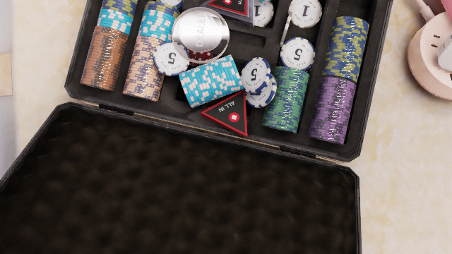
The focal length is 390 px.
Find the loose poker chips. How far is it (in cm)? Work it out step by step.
Location: (253, 71)
Endpoints: (247, 93), (264, 59)
Apparent size = √((264 - 247)² + (93 - 59)²) = 38 px
Physical size ≈ 4.1 cm
Depth = focal length · physical size / apparent size = 390 · 4.1 / 38 = 42.1 cm
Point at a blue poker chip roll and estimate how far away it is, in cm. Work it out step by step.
Location: (201, 87)
Endpoints: (184, 91), (237, 71)
Apparent size = √((237 - 184)² + (91 - 71)²) = 57 px
Physical size ≈ 5.9 cm
Depth = focal length · physical size / apparent size = 390 · 5.9 / 57 = 40.4 cm
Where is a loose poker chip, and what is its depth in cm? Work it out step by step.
Location: (174, 61)
Endpoints: (158, 70), (178, 53)
Apparent size = √((178 - 158)² + (70 - 53)²) = 26 px
Physical size ≈ 2.9 cm
Depth = focal length · physical size / apparent size = 390 · 2.9 / 26 = 43.5 cm
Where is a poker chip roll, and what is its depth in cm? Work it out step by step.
Location: (345, 31)
Endpoints: (328, 45), (362, 52)
Apparent size = √((362 - 328)² + (52 - 45)²) = 35 px
Physical size ≈ 3.7 cm
Depth = focal length · physical size / apparent size = 390 · 3.7 / 35 = 41.2 cm
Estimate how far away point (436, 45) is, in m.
0.447
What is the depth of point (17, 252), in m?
0.320
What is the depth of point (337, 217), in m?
0.377
